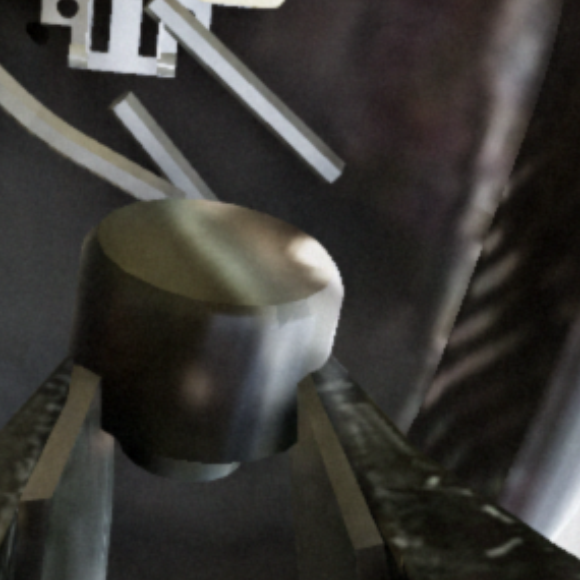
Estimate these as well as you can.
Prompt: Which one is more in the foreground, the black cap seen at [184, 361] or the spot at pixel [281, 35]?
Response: The black cap seen at [184, 361].

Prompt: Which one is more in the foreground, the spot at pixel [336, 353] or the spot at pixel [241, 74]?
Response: The spot at pixel [241, 74].

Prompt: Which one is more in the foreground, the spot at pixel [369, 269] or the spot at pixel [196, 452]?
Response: The spot at pixel [196, 452].

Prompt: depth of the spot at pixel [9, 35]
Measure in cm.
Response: ~16.6 cm.

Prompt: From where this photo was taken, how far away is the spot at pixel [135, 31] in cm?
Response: ~16.3 cm.

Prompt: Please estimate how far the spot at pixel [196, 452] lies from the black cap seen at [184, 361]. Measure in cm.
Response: ~1.2 cm.

